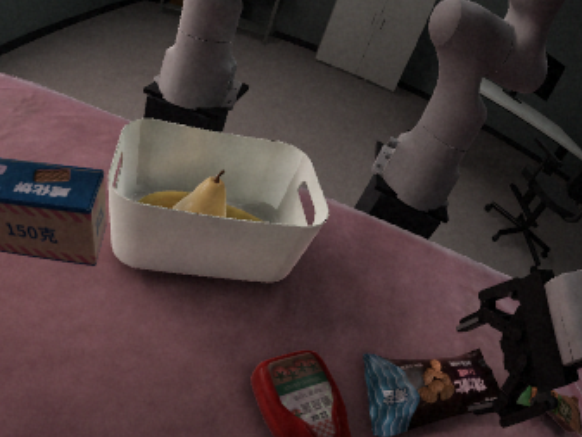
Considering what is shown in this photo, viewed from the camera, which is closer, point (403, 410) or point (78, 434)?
point (78, 434)

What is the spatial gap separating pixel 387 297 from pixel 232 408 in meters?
0.276

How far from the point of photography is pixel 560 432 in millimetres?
431

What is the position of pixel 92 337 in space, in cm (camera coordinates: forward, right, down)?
(32.4, -19.2, 12.0)

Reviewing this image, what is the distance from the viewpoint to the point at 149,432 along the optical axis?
0.283m

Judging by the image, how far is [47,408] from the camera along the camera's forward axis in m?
0.256

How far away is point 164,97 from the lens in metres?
0.693

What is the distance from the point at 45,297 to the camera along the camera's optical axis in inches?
13.00

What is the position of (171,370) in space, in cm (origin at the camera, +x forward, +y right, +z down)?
(33.6, -11.2, 14.9)

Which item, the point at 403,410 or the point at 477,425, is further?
the point at 477,425

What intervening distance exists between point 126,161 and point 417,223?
1.813 ft

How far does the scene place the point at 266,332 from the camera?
0.409m

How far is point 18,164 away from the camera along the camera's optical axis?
0.210m

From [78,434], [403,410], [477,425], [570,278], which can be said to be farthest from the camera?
[477,425]

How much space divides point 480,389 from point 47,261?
55.0 centimetres

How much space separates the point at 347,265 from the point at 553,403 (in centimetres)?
33.4

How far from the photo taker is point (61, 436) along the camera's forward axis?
0.804 ft

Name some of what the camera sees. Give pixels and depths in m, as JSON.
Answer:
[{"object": "white bin", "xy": [259, 177], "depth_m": 0.522}, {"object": "red ketchup bottle", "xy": [296, 420], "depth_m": 0.306}]
